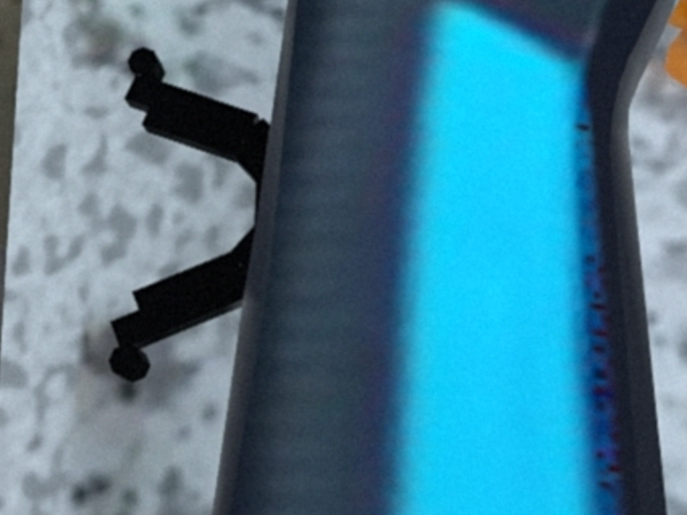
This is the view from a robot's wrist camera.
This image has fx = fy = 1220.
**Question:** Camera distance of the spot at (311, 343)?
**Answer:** 4.5 inches

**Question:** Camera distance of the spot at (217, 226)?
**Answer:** 7.9 inches

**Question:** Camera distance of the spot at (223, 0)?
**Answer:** 8.4 inches

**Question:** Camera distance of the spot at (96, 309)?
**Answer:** 7.9 inches

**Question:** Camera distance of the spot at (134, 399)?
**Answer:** 7.7 inches

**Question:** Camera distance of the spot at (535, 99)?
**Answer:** 4.7 inches

